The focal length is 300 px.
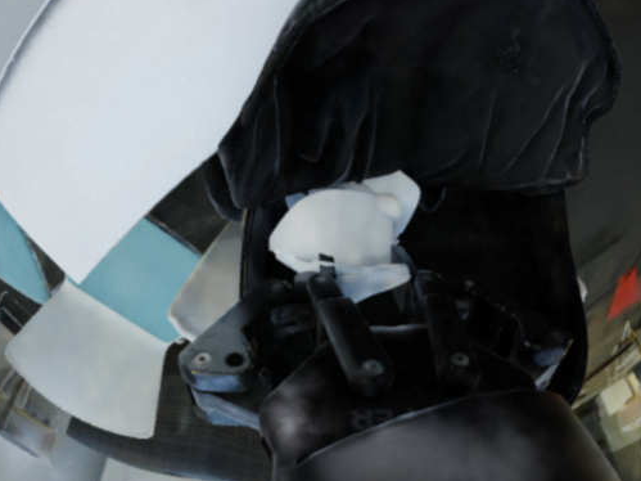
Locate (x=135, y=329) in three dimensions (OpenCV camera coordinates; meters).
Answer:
(-0.571, 0.281, 0.788)

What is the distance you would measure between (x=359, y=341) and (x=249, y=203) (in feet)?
0.45

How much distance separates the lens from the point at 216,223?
1.10 metres

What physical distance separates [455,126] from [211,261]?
282mm

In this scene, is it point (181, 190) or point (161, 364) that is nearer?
point (161, 364)

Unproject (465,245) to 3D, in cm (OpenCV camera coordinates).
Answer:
(14.9, 0.5, 28.5)

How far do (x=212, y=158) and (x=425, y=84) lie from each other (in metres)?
0.19

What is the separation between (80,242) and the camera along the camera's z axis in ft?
0.83

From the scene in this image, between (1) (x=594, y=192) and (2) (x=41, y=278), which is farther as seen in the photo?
(1) (x=594, y=192)

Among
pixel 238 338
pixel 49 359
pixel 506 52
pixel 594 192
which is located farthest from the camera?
pixel 594 192

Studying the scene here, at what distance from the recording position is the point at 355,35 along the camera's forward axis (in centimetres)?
12.0

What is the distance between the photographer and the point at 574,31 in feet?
0.37

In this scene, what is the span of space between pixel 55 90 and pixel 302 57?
0.22 metres

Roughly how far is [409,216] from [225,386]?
0.16 meters

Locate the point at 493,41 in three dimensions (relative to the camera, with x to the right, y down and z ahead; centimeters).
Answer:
(9.4, -10.5, 11.8)

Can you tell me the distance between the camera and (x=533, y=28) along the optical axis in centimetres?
11.1

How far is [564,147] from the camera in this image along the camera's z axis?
0.607ft

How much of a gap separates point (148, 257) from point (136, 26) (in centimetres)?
56.8

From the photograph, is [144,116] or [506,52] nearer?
[506,52]

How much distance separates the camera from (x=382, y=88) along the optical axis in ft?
0.45

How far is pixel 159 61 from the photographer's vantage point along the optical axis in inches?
6.25

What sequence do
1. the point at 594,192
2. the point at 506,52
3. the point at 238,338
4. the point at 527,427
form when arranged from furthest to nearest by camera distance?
the point at 594,192
the point at 506,52
the point at 238,338
the point at 527,427

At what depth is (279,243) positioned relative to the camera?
0.18 m
